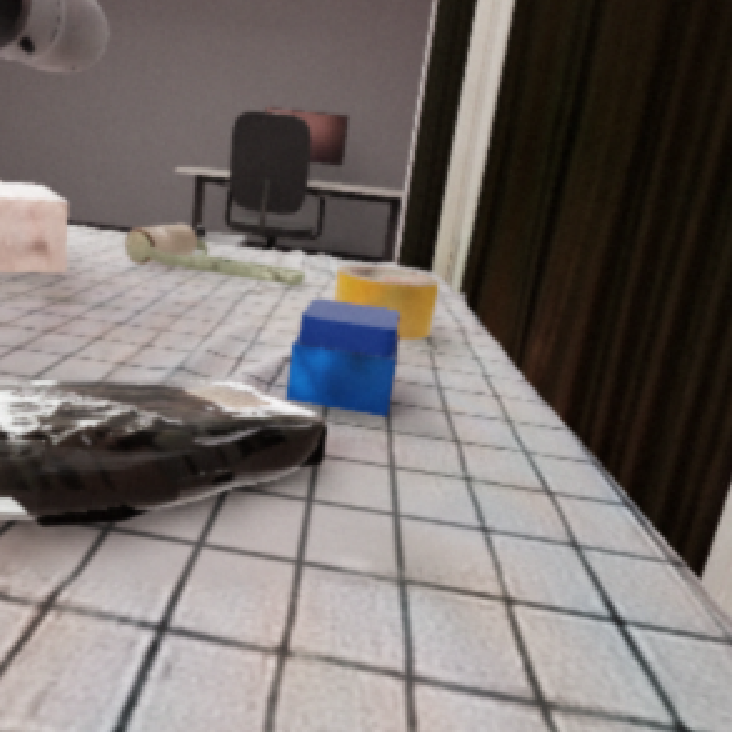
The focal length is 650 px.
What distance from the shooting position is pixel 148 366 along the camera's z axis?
0.424 metres

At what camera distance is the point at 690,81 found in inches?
33.40

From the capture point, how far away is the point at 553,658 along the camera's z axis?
0.226 m

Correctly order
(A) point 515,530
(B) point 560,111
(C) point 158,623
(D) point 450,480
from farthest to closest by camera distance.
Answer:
(B) point 560,111 > (D) point 450,480 > (A) point 515,530 > (C) point 158,623

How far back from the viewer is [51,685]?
0.568ft

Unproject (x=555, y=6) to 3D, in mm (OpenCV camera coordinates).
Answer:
(290, -564, 1021)

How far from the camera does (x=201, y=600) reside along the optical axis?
0.217 meters

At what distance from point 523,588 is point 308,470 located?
0.360 feet

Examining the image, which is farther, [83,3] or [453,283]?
[453,283]

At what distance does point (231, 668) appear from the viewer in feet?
0.632

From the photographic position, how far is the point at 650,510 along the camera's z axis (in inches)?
36.57

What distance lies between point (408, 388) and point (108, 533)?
260mm

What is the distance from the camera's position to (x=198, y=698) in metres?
0.180

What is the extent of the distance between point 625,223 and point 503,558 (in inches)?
30.55

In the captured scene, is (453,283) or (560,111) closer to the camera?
(560,111)

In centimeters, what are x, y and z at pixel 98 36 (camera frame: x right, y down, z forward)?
(-27.0, -33.3, 60.1)

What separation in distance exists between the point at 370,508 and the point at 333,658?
0.095m
